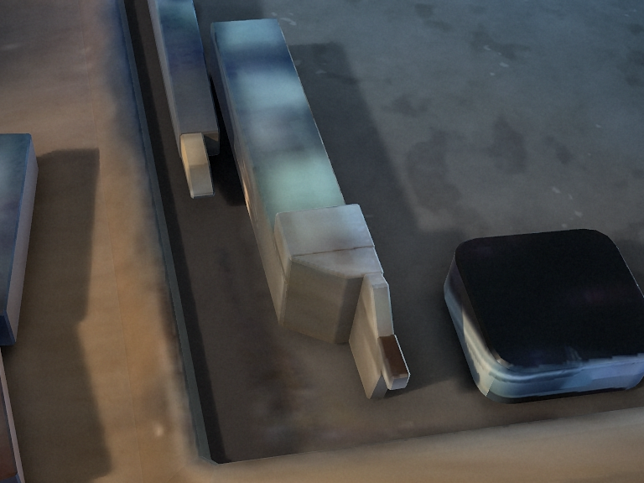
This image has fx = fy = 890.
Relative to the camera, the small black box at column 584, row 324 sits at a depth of 240 millimeters.
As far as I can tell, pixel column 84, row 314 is 248 millimeters from the camera.
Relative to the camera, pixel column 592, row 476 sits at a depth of 232 millimeters.
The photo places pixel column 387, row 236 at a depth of 279 millimeters.
